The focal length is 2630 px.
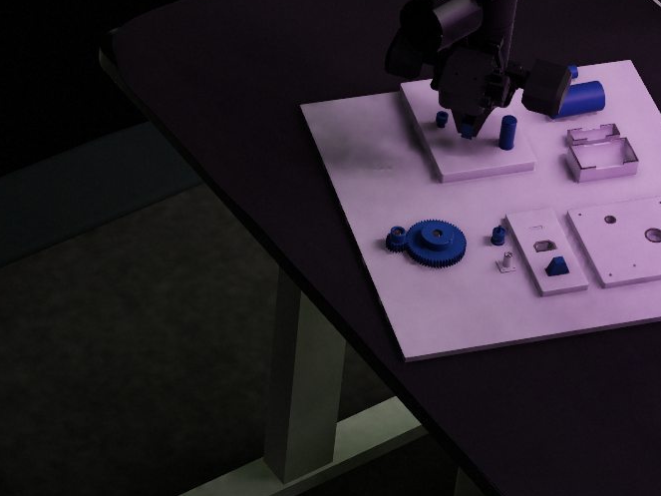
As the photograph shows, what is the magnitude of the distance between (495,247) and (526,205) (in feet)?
0.246

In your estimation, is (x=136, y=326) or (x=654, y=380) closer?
(x=654, y=380)

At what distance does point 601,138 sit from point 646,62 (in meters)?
0.165

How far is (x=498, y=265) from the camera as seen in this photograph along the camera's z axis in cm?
267.1

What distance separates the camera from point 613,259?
8.788 ft

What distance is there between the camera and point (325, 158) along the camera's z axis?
9.092ft

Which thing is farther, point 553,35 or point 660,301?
point 553,35

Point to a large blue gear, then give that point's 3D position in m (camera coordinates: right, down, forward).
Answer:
(419, 251), at (0.090, 0.004, 2.665)

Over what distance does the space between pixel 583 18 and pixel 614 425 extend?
2.037ft

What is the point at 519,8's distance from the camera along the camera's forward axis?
117.61 inches

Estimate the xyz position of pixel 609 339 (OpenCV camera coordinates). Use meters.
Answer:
(0.278, 0.091, 2.619)

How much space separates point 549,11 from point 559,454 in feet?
2.203

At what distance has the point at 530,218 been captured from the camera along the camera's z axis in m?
2.715

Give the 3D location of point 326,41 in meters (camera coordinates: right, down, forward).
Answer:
(-0.004, -0.230, 2.921)

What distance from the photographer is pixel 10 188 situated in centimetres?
391.7

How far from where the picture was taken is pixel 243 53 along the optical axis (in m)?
2.896

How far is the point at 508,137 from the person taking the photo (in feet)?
9.081

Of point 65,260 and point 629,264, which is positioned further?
point 65,260
